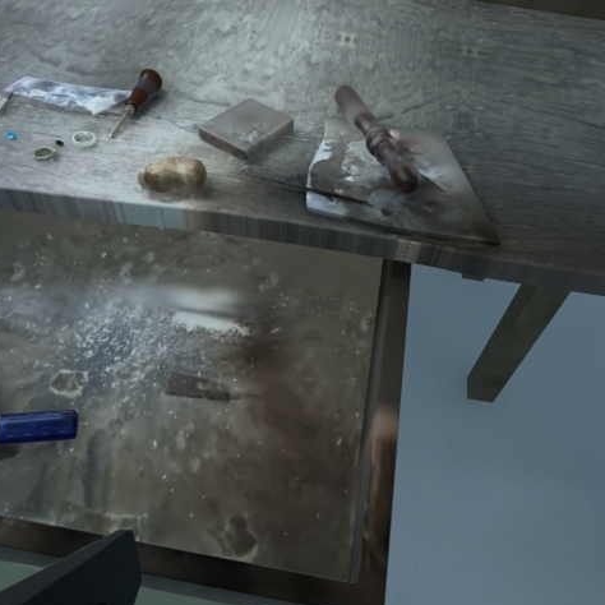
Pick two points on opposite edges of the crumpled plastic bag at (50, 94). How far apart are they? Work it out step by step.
True span ≈ 11.4 cm
Edges: (5, 88), (117, 103)
Span in the image = √((117 − 5)² + (103 − 88)²) = 113 px
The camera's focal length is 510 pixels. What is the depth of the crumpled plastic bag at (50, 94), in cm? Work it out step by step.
Depth = focal length × true span ÷ span in the image = 510 × 11.4 ÷ 113 = 51.5 cm
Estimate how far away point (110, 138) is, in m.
0.495
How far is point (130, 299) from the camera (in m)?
0.511
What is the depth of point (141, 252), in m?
0.547
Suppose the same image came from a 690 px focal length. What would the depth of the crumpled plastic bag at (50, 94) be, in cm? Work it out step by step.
Depth = focal length × true span ÷ span in the image = 690 × 11.4 ÷ 113 = 69.6 cm
